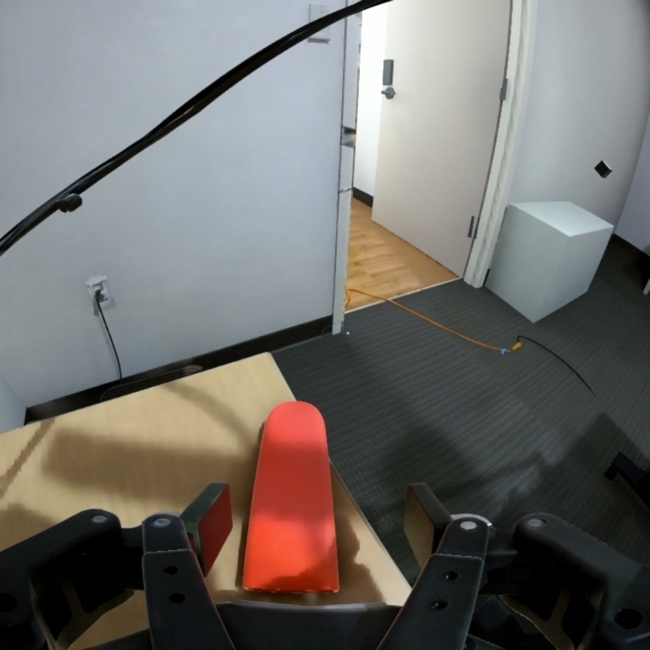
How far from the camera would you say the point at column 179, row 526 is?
2.8 inches from the camera.
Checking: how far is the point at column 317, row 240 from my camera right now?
43.7 inches from the camera.
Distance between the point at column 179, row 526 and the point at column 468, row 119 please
About 72.9 inches.
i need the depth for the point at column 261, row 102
Its depth is about 29.5 inches.
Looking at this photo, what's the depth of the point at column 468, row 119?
Roughly 53.8 inches from the viewpoint.
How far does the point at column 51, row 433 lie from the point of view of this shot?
7.0 inches, roughly.
